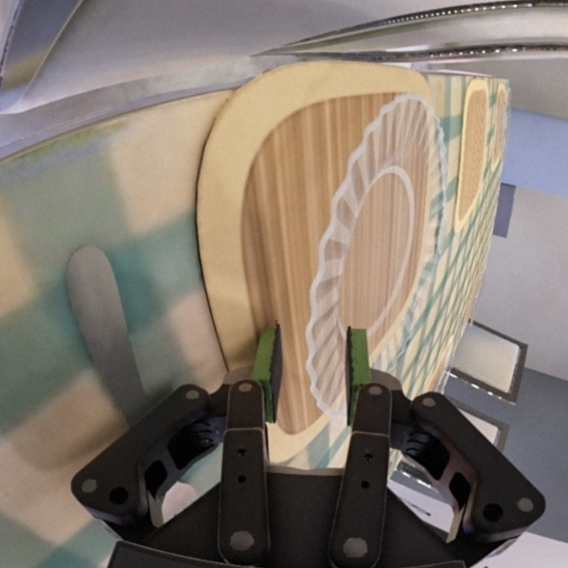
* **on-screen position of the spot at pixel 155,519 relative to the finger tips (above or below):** Below
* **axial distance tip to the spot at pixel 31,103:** 5 in
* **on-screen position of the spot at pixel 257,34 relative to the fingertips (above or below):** Above
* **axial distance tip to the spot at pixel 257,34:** 7 in
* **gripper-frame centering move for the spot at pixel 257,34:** 2 in to the left and 7 in up
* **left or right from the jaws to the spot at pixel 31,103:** Left
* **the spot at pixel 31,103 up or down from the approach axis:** Up
